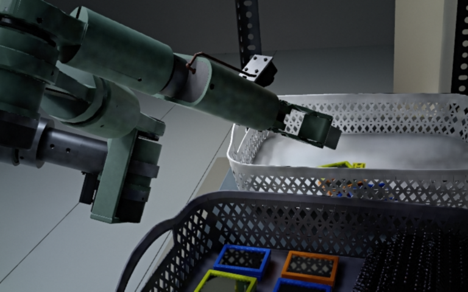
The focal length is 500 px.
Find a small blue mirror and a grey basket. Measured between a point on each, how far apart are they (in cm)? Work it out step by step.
Small blue mirror: at (236, 256), depth ≈ 53.2 cm
Grey basket: at (409, 209), depth ≈ 49.9 cm
Gap across the image ≈ 18.1 cm
Depth gap = 53.2 - 49.9 = 3.3 cm
Distance = √(gap across the image² + depth gap²) = √(18.1² + 3.3²) = 18.4 cm
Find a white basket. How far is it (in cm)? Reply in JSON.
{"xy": [286, 169], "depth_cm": 59.3}
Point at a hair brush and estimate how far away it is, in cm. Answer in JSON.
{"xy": [445, 281], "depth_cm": 41.3}
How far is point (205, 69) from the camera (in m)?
0.423
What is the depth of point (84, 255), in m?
2.185
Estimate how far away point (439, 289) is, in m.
0.411
